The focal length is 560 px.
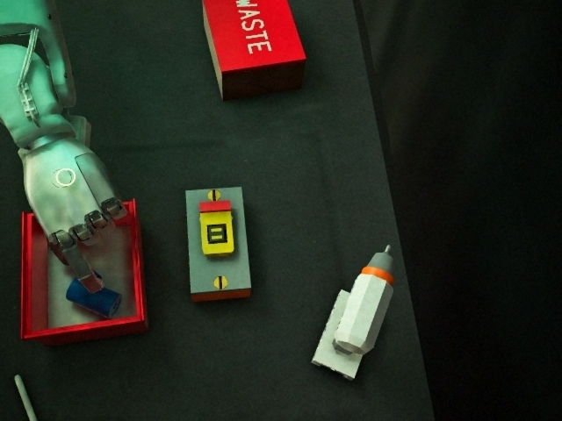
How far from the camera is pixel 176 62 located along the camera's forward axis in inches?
34.26

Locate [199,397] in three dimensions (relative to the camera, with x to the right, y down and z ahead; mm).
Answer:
(-98, 226, 670)

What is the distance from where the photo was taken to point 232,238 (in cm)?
69.7

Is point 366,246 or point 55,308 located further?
point 366,246

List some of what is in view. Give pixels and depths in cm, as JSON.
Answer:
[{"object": "box", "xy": [255, 79], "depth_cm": 81.7}, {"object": "drill", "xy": [374, 295], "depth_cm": 60.1}]

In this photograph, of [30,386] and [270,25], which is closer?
[30,386]

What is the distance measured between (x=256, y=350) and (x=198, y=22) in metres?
0.54

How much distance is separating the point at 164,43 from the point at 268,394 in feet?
1.83

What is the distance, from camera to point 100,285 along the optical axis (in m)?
0.64

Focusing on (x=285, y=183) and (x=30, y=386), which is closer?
(x=30, y=386)

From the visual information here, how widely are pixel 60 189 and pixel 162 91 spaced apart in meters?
0.31

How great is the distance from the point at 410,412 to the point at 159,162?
18.66 inches

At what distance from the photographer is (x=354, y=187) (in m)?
0.80

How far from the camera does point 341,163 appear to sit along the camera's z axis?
0.82 meters

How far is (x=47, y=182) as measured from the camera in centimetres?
58.7

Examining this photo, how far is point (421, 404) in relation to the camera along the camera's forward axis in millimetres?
687

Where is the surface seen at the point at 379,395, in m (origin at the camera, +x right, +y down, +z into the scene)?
(0.122, 0.229, 0.688)

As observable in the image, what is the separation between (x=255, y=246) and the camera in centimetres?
75.6
